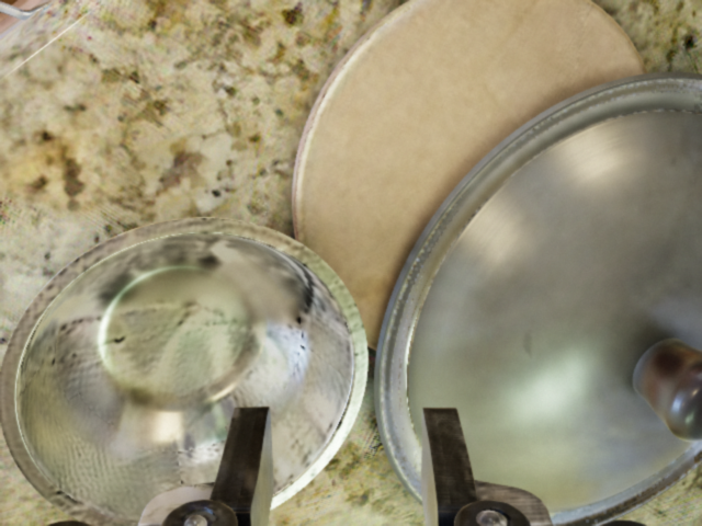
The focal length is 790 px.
| offset to the surface at [544, 124], gripper frame | 85 mm to the right, 43 mm up, 193 mm forward. |
| camera range to the surface at [153, 489] | 327 mm. |
| left/right shift for the surface at [153, 489] | 81 mm to the left. |
| the surface at [533, 27] side-to-side offset from the fingertips | 77 mm to the right. |
